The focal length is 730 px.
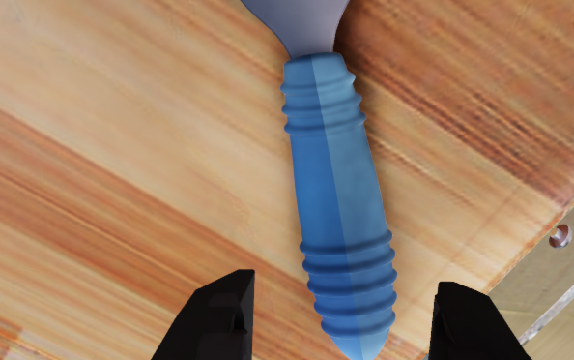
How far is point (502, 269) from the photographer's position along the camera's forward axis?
206 mm

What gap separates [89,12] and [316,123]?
0.061 m

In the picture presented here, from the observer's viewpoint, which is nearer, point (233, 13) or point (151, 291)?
point (233, 13)

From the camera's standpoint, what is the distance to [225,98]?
184 millimetres

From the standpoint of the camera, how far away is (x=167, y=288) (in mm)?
212

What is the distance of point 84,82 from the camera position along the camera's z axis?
183mm

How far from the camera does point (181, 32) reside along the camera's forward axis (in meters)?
0.176

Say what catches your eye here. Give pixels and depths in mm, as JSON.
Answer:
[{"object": "spoon", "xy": [339, 243], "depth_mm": 190}]

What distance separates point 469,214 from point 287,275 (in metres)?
0.054

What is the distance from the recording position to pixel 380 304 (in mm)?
193

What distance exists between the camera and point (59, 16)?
17.5 centimetres

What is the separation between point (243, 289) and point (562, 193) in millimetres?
95

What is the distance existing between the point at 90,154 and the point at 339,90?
69mm

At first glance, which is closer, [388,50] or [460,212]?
[388,50]

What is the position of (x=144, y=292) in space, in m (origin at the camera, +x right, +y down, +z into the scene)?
(-0.041, 0.033, 0.213)

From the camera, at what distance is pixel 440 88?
7.13 inches

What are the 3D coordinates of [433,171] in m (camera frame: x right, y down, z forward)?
(0.039, -0.002, 0.192)
